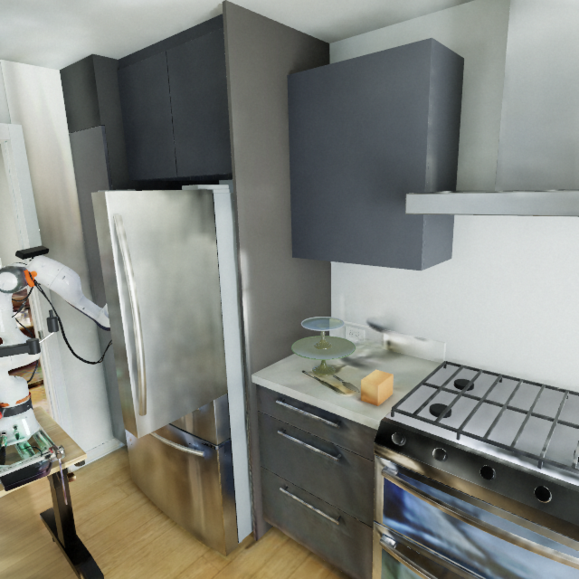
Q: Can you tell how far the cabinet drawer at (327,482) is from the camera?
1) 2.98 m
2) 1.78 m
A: 2)
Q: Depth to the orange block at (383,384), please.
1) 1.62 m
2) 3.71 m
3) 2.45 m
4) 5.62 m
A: 1)
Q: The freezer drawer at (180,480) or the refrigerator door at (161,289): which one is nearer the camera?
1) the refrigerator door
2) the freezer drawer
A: 1)
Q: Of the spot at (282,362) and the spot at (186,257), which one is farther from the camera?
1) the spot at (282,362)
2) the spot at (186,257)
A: 1)
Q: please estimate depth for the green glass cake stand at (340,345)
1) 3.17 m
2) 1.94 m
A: 2)
